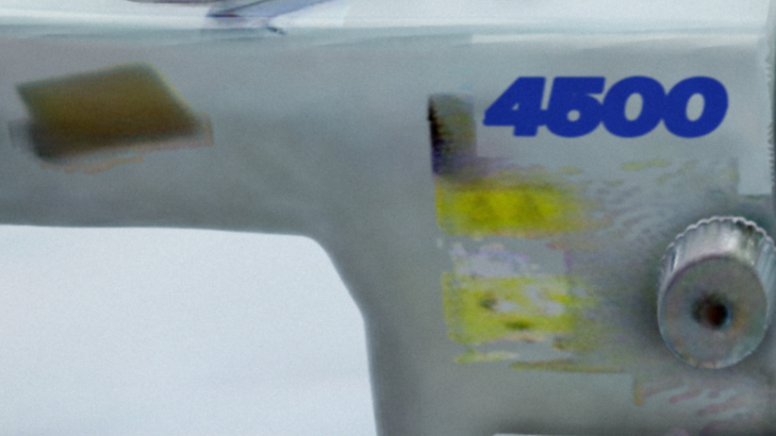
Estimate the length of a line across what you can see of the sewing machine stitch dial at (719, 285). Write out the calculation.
Physical size ≈ 4.7 cm
Endpoints: (719, 217), (719, 367)
Apparent size = 367 − 217 = 150 px
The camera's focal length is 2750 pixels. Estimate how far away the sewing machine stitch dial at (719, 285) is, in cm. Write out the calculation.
Distance from the camera = focal length × physical size / apparent size = 2750 × 4.7 / 150 = 86.2 cm
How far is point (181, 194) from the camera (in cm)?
88.8
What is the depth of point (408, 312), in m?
0.887
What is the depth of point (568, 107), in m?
0.856
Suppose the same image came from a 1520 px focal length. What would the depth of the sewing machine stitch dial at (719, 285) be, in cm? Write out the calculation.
Distance from the camera = focal length × physical size / apparent size = 1520 × 4.7 / 150 = 47.6 cm
